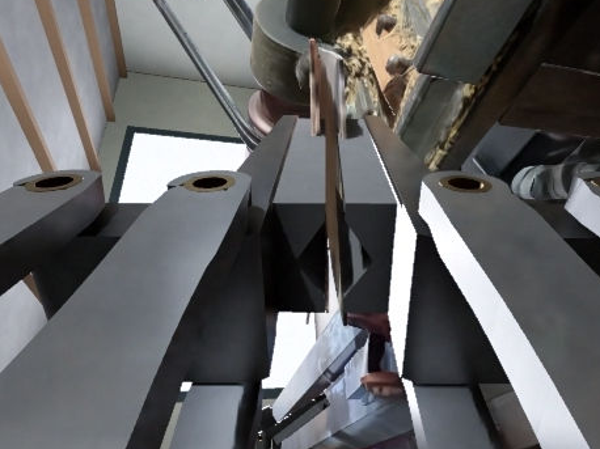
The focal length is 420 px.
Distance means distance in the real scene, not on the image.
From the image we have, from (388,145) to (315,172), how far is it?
0.068 feet

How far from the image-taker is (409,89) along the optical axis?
275 millimetres

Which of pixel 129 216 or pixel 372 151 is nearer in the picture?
pixel 129 216

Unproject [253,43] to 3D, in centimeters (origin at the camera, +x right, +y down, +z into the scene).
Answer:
(-4.2, -16.6, 38.5)

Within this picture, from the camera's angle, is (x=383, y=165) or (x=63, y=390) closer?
(x=63, y=390)

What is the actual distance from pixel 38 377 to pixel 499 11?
0.236 metres

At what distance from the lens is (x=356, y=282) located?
65 mm

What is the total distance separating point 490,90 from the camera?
8.87 inches

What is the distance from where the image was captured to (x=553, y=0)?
18.2cm

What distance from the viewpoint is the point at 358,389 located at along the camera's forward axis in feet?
3.370

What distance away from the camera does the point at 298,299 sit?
67 millimetres

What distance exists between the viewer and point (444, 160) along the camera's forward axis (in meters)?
0.276

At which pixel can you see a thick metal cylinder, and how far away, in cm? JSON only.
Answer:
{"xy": [304, 3], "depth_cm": 34.6}

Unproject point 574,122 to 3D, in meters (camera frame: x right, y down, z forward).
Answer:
(0.172, -0.064, 0.251)

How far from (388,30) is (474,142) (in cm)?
11.3

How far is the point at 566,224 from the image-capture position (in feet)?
0.158

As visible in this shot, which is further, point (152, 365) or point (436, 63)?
point (436, 63)
